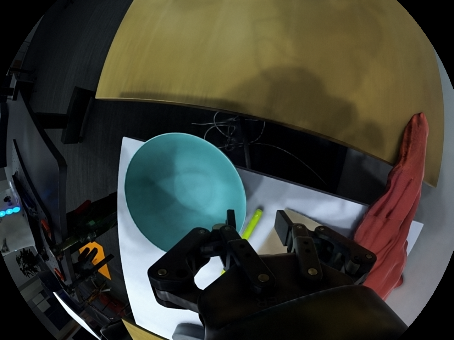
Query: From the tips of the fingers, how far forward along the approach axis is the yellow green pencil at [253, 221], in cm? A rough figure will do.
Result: 7 cm
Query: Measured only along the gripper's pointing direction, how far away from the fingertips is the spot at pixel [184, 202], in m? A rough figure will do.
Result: 0.09 m
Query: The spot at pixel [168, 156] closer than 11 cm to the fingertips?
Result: Nope
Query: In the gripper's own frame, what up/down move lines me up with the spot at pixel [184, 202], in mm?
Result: 19 mm down
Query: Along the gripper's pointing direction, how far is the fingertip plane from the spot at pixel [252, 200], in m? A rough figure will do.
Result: 0.08 m
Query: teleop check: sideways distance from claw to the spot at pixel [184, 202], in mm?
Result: 98 mm to the left
